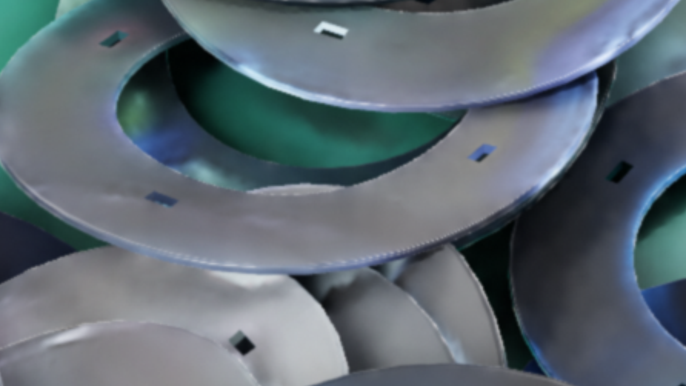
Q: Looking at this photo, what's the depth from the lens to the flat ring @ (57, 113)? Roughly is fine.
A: 60 cm
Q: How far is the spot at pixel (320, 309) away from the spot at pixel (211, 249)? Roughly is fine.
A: 2 cm
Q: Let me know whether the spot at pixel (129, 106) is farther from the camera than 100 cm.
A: no
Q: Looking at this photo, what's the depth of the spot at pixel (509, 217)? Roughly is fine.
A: 60 cm
